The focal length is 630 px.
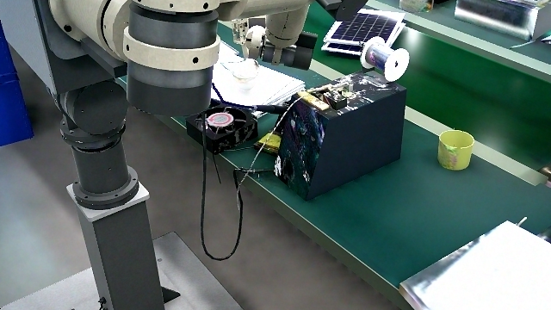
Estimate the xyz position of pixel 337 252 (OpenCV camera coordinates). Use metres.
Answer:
(0.110, 0.175, 1.126)

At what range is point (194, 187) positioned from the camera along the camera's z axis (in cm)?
252.0

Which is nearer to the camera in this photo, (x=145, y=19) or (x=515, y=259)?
(x=145, y=19)

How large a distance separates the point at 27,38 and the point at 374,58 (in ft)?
2.078

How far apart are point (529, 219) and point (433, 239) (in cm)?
19.3

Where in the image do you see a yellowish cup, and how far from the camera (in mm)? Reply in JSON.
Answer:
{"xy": [455, 151], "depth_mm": 1261}

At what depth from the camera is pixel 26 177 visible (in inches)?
102.71

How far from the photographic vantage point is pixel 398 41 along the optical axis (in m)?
1.867

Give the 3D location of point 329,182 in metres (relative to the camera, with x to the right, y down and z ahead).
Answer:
(0.105, 0.055, 1.228)

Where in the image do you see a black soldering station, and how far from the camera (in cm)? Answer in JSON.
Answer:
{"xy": [330, 162], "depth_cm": 120.2}

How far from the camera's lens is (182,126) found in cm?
146.4

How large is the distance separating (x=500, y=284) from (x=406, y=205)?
0.257 meters

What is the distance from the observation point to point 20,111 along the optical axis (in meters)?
2.781

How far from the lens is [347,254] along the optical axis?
1.101m

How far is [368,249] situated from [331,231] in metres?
0.079

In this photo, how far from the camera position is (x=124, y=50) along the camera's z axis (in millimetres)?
770

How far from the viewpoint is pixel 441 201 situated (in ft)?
3.953

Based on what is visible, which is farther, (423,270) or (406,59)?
(406,59)

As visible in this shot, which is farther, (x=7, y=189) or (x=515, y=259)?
(x=7, y=189)
